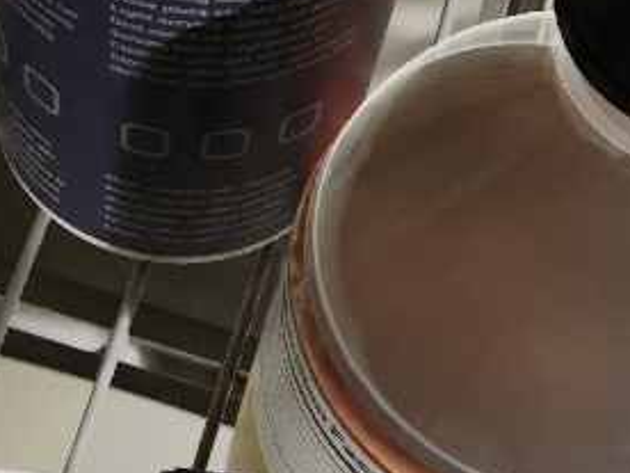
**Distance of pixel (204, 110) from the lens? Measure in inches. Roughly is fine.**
11 inches.

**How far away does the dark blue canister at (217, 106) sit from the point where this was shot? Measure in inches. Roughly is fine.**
11 inches.

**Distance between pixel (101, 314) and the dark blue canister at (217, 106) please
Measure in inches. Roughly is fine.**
30 inches.

